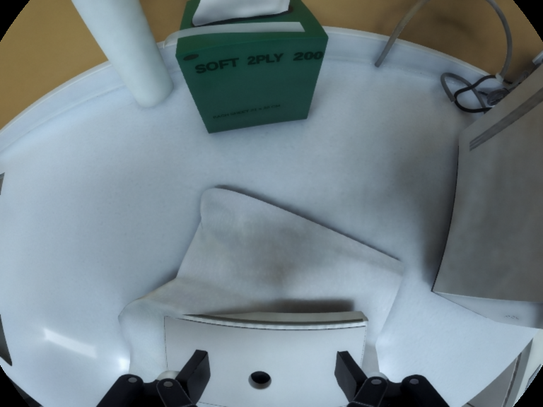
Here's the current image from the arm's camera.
Camera-to-hose at pixel 411,13 range in millimeters? 146 mm
Estimate how far from the lens the white cylinder at pixel 151,85 is. In millimeters, please. 212 mm
Find the difference in distance from the camera, the surface at 495,167 versus the surface at 503,233. In millimeters, please. 30 mm
So how far away from us is the surface at 331,164 in this picture in millimeters? 227 mm
please estimate depth for the black power cable at pixel 458,92
In millimeters, please. 258 mm
Please compute the straight-line distance between the black power cable at pixel 458,92 and the green tissue box at pixel 234,50. In millimeters, please. 403 mm
Which has the lower depth value, the green tissue box at pixel 234,50 or the surface at 366,181? the green tissue box at pixel 234,50
What depth would a depth sensor at the camera report for the surface at 121,124 in millimeters? 238 mm
